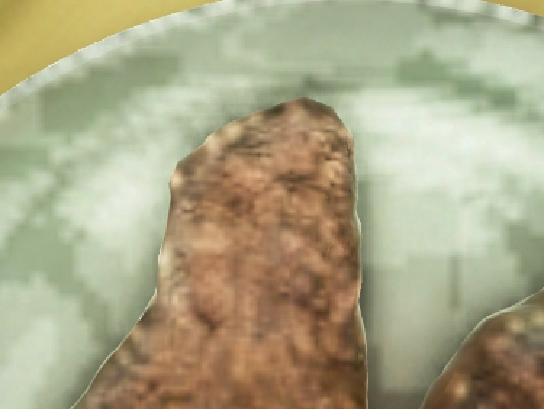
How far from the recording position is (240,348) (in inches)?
4.37

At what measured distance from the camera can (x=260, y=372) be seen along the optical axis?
0.365ft

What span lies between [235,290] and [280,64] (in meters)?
0.05

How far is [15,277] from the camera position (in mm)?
125

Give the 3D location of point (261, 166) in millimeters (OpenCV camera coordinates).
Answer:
(-2, -8, 123)

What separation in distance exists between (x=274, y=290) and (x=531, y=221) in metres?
0.06

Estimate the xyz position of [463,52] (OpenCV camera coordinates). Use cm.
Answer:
(4.2, -3.3, 12.5)

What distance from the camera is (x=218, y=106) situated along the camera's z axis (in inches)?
5.27

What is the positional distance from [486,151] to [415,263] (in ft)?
0.10

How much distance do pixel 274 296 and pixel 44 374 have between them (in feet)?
0.17

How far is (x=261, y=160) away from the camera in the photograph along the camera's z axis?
12.3 cm

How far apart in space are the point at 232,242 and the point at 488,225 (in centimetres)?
5.8

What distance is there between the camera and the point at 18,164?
0.12m

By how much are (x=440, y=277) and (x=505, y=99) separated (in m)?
0.04

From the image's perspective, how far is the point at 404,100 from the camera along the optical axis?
0.14 meters

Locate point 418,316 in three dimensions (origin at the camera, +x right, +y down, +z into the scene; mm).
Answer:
(31, 24, 126)

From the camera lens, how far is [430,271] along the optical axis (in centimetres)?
12.9

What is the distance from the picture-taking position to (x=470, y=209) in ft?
0.44
